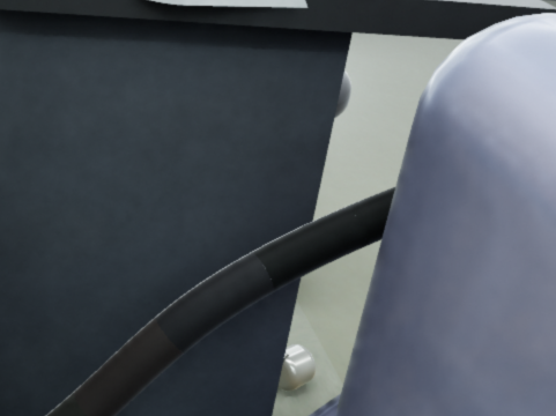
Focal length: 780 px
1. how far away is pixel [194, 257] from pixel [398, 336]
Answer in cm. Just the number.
13.1
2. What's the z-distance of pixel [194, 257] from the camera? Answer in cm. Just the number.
31.8
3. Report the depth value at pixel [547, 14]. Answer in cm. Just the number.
19.3
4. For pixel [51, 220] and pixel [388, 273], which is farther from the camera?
pixel [51, 220]
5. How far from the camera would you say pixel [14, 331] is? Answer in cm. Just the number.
31.2
